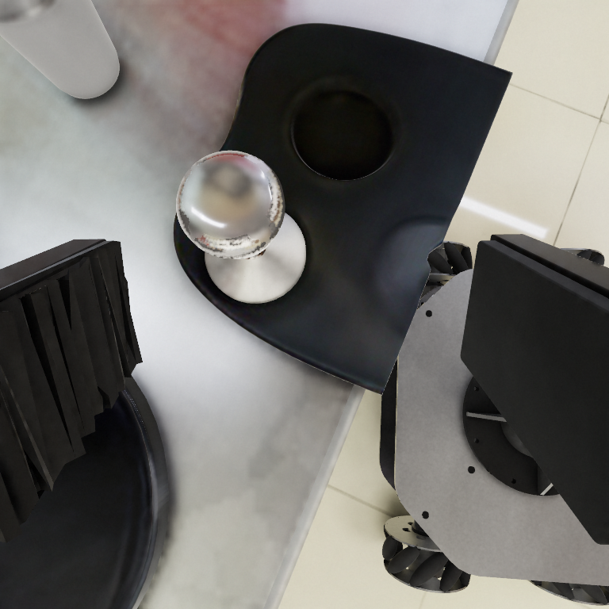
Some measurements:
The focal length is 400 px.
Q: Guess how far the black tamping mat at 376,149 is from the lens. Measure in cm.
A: 24.1
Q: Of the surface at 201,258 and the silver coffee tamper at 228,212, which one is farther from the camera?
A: surface at 201,258
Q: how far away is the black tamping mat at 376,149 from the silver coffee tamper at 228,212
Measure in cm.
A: 13.2
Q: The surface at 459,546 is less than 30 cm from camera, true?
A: nope
